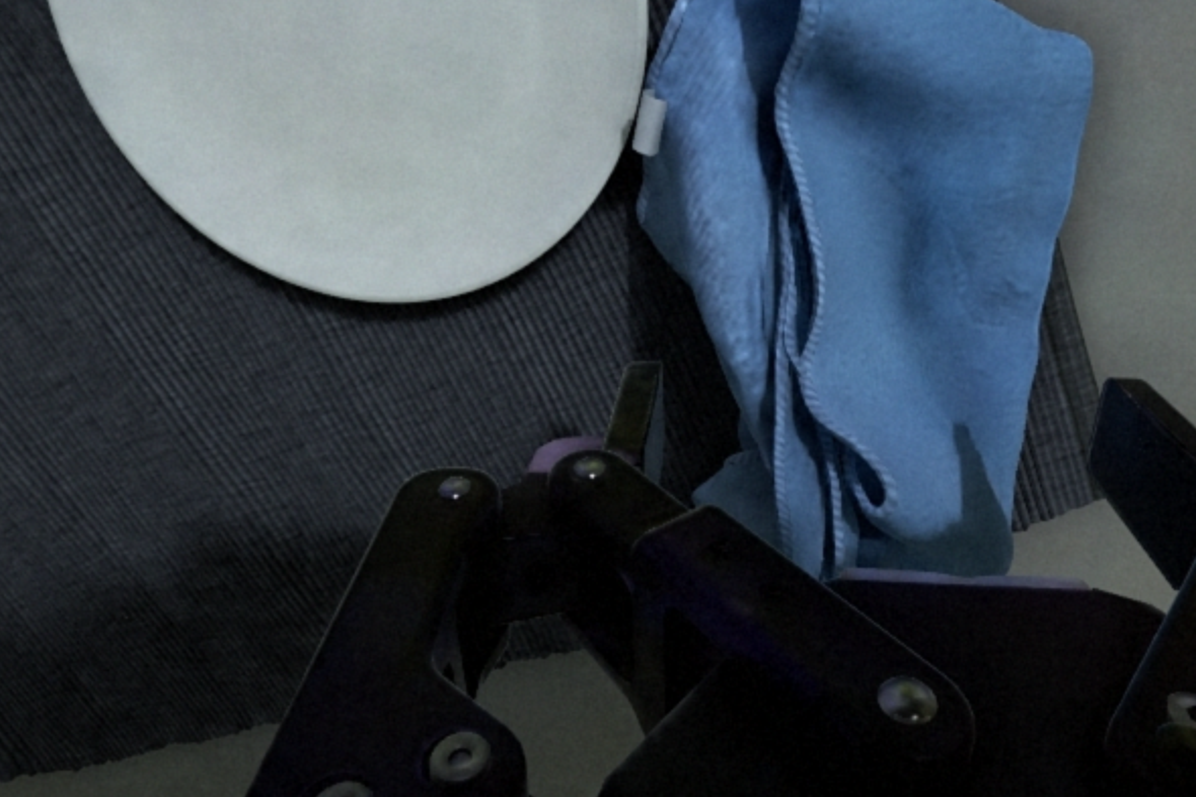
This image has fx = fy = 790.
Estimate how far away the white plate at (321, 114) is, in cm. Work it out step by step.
Physical size ≈ 13.9 cm
Edges: (55, 25), (648, 25)
Size in the image = 648 - 55 = 593 px
Distance = focal length · physical size / size in the image = 790 · 13.9 / 593 = 18.5 cm
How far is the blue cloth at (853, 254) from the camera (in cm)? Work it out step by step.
Physical size ≈ 10.1 cm
Edges: (638, 218), (1047, 288)
Size in the image = √((1047 - 638)² + (288 - 218)²) = 415 px
Distance = focal length · physical size / size in the image = 790 · 10.1 / 415 = 19.2 cm
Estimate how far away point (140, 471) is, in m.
0.244
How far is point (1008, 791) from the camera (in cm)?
7.0
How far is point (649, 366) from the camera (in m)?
0.151
